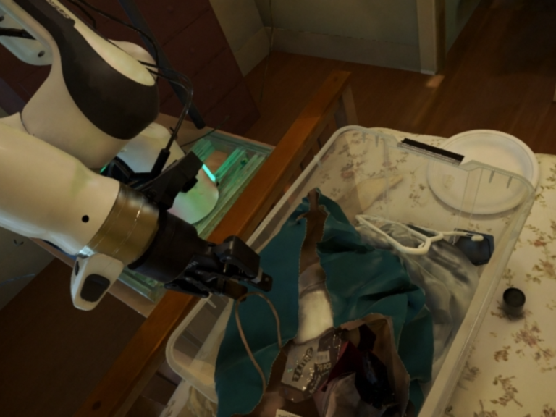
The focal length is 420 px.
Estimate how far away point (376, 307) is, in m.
0.58
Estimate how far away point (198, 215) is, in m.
1.00
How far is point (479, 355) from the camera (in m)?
0.78
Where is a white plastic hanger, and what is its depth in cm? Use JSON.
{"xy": [426, 247], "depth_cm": 61.5}
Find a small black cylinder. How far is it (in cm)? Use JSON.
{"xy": [510, 297], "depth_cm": 79.3}
